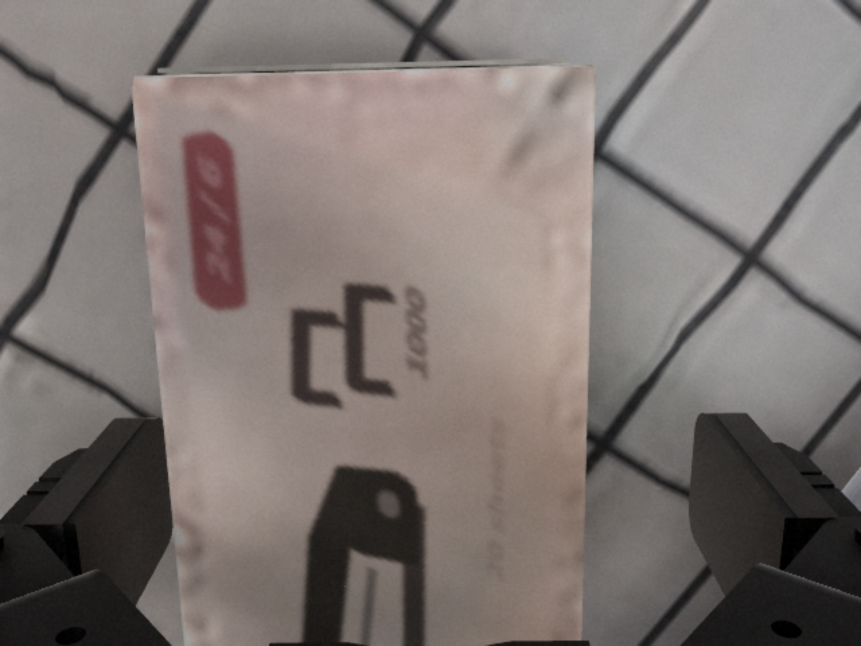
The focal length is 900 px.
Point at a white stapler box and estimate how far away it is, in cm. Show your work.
Position in the image: (408, 401)
Endpoints: (157, 364), (588, 353)
Apparent size = √((588 − 157)² + (364 − 353)²) = 431 px
Real size ≈ 6.0 cm
Distance from the camera = focal length × real size ÷ apparent size = 900 × 6.0 ÷ 431 = 12.5 cm
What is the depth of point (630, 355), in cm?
18.6
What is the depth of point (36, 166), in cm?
17.2
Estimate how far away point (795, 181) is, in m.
0.177
